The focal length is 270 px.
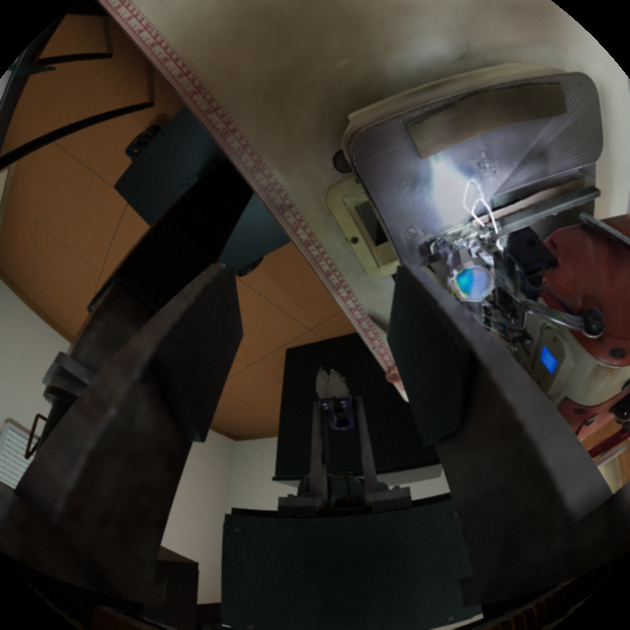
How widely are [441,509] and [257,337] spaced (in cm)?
159.4

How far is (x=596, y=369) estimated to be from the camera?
0.067m

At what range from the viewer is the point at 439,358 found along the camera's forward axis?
0.147 ft

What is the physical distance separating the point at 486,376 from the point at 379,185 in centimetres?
15.1

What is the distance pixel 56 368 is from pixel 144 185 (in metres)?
0.742

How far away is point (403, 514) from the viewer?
0.118 meters

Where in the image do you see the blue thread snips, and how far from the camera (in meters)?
(331, 381), 0.150 meters

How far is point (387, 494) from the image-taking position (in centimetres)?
13.1

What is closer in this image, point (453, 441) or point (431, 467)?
point (453, 441)

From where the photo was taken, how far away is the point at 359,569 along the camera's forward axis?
0.328 feet

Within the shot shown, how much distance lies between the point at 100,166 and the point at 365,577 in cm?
146.7

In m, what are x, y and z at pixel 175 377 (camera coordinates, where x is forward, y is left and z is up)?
(0.039, 0.022, -0.010)

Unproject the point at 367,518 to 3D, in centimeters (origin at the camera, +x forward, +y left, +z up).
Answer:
(12.1, -2.9, -11.5)

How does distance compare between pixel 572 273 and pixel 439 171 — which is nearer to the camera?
pixel 572 273

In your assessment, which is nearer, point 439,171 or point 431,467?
point 439,171

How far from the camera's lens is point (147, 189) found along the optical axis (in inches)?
27.53

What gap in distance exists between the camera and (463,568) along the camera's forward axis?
8.6cm

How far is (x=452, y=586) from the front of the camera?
0.080 m
